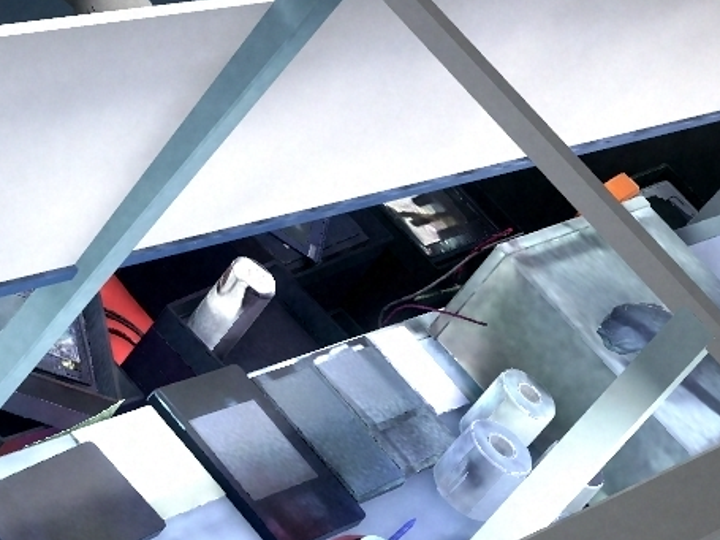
- I need the actual distance from the point at (616, 320) to the black tablet at (60, 528), not the on-screen one.
- approx. 0.98 meters
- Compute the depth of the flat black slab at (219, 414) in camera coordinates.
- approx. 3.42 meters
- I want to know how far the point at (154, 336) is from the camera.
- approx. 3.93 meters
- What depth does the camera see the point at (217, 30) at?
- approx. 2.69 meters
- In the actual world, the flat black slab at (219, 414) is how far from the point at (217, 30)?
- approx. 0.83 meters
- How far would I have to move to get from the point at (568, 536) to the point at (154, 336) in a straight line?
- approx. 1.81 meters
